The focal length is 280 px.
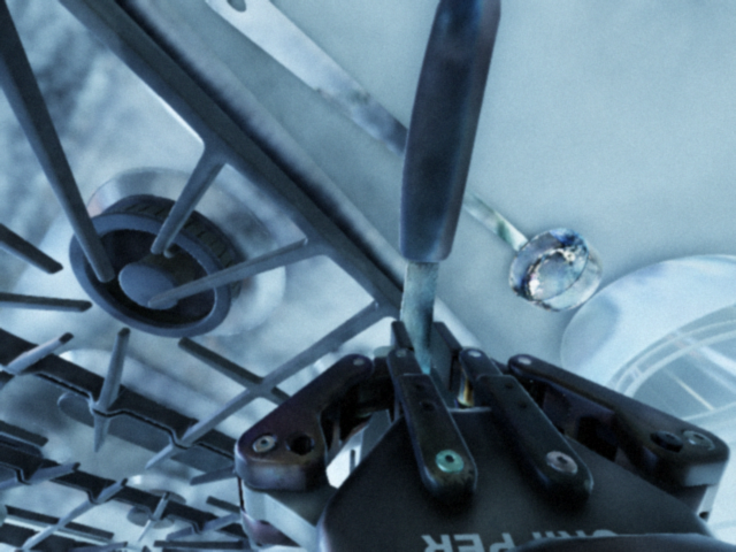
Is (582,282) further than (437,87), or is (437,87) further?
(582,282)

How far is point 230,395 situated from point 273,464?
0.353 metres

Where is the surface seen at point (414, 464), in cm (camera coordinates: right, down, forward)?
(1.2, 4.6, 7.0)

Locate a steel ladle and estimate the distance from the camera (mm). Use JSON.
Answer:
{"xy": [315, 67], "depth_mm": 154}

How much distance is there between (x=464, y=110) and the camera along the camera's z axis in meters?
0.125

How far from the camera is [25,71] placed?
12.5cm

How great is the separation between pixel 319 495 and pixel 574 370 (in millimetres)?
243

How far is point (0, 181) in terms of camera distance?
200 mm

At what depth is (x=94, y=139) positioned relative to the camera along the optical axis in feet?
0.674

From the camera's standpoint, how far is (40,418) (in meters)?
0.396

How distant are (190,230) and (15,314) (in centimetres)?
26.4

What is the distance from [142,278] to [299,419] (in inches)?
7.93

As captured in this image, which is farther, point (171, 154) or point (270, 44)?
point (171, 154)

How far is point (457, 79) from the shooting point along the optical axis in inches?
4.81

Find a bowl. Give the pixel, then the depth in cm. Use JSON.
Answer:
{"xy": [665, 307], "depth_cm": 17.8}

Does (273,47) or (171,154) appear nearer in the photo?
(273,47)

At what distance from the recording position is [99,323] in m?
0.302

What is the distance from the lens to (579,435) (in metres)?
0.099

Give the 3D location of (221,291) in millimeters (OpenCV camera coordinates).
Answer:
(-116, 12, 225)
